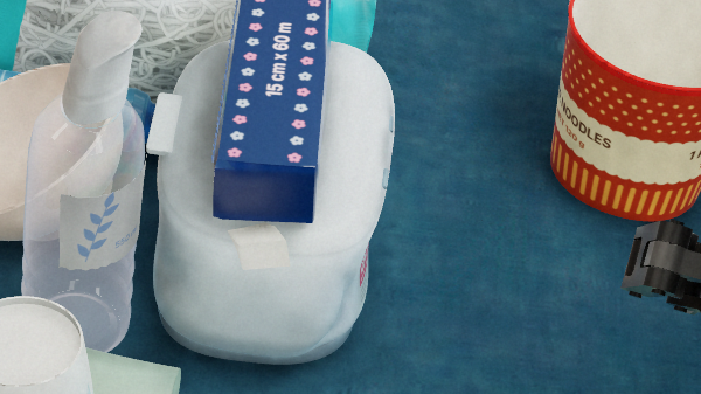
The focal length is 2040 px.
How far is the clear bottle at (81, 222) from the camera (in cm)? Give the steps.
Actual size ≈ 5.6 cm
Edge pixels: (24, 216), (138, 228)
Apparent size = √((138 − 24)² + (228 − 216)²) = 115 px
Distance from the camera = focal length × actual size ÷ apparent size = 2040 × 5.6 ÷ 115 = 99.3 cm
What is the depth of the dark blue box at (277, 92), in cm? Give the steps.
Actual size ≈ 5.0 cm
Edge pixels: (223, 88), (325, 97)
Apparent size = √((325 − 223)² + (97 − 88)²) = 102 px
Distance from the camera = focal length × actual size ÷ apparent size = 2040 × 5.0 ÷ 102 = 100.0 cm
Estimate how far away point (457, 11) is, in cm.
130.4
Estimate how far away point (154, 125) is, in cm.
102.7
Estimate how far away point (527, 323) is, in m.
1.095
